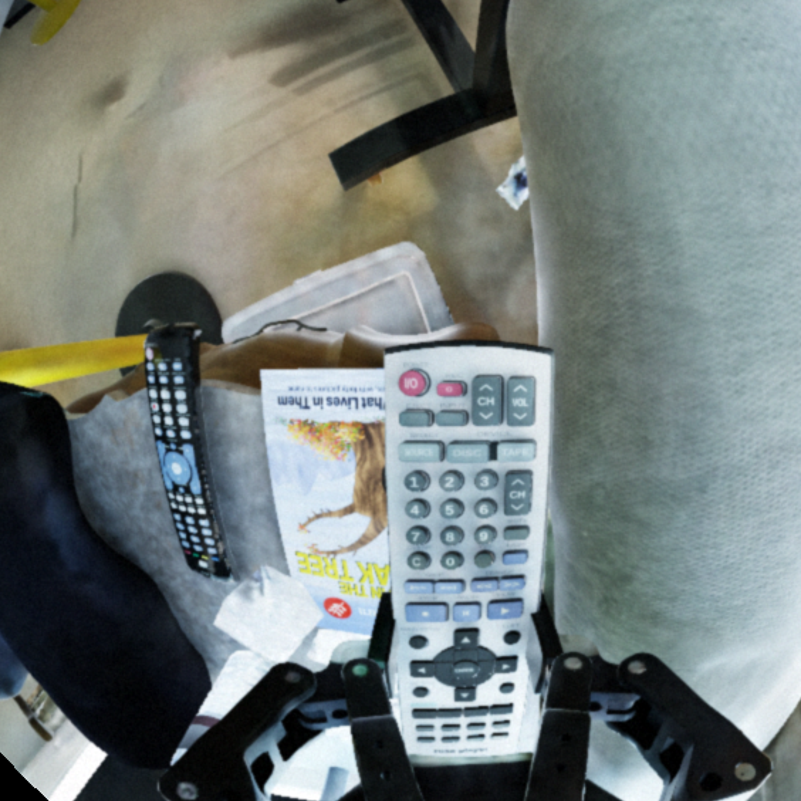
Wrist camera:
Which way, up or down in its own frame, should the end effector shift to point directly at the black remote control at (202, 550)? down
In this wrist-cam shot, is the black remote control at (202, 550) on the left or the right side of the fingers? left
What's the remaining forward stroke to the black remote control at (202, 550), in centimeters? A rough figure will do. 11
